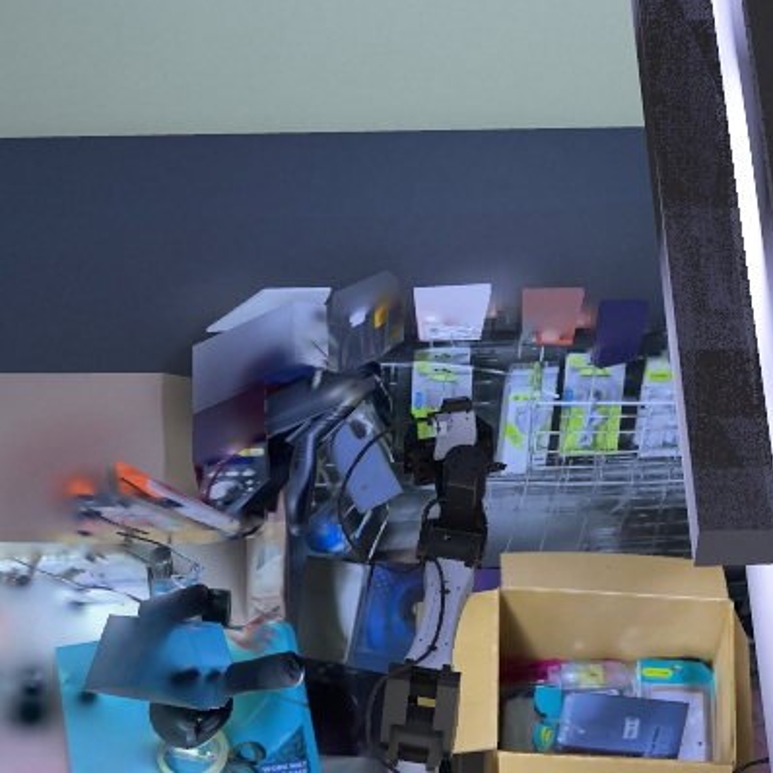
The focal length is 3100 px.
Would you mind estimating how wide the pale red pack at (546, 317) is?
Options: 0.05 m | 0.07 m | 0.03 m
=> 0.07 m
